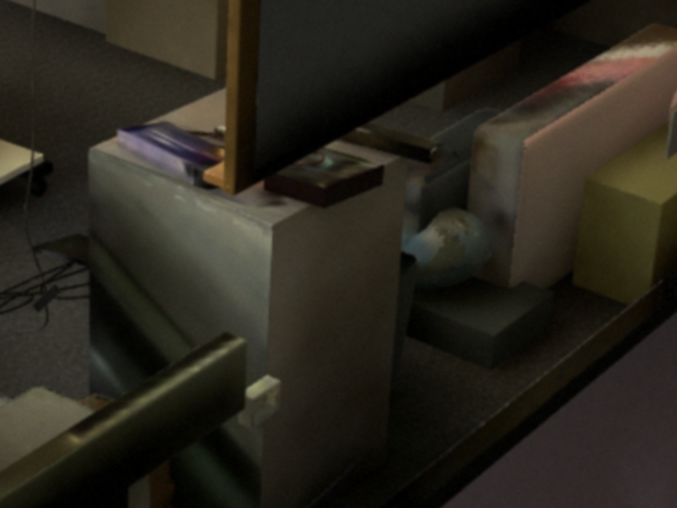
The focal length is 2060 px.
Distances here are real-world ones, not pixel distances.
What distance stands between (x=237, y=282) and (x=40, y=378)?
860 millimetres

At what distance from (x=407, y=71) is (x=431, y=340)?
120.8cm

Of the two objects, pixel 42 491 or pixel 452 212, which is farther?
pixel 452 212

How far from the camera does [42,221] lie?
4.925 meters

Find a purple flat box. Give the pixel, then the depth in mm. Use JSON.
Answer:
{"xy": [162, 138], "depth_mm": 3699}

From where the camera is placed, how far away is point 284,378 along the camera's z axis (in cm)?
369.9

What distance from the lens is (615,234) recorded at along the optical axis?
15.316ft

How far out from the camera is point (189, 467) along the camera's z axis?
3.868 metres

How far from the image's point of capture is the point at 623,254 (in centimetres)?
467.4

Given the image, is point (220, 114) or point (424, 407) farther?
point (424, 407)

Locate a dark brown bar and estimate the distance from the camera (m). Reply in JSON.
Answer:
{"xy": [402, 143], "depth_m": 3.750}

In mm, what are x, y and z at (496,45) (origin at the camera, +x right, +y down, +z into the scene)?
(280, -368, 3638)

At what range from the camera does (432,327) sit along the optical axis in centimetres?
449.0

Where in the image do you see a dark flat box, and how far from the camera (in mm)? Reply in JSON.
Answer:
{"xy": [320, 183], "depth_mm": 3557}

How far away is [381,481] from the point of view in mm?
4049

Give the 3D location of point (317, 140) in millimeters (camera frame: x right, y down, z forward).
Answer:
(-33, -179, 3243)

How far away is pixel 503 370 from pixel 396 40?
1.275m

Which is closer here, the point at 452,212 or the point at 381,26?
the point at 381,26

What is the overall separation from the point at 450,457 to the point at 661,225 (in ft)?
2.895

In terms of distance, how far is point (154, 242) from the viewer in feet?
12.160
